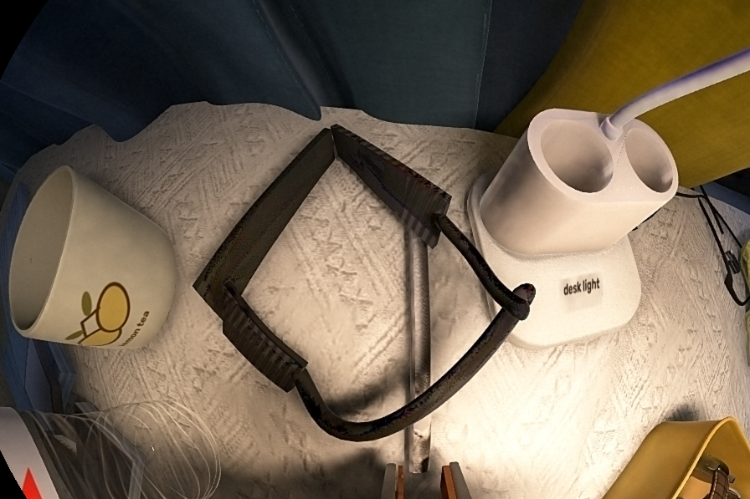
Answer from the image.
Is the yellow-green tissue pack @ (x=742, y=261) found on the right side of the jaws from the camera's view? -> Yes.
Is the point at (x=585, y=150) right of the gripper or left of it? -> Looks like right.
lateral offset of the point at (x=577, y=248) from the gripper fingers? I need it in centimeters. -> Best guess: 8.3 cm right.
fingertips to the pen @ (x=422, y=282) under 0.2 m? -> Yes.
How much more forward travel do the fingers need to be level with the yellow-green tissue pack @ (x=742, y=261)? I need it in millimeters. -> Around 47 mm forward.
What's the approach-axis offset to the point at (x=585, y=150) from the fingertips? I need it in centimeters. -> The point at (x=585, y=150): 0.9 cm.
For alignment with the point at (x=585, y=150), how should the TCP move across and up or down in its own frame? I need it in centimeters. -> Shift 7.0 cm right and 14.2 cm up.
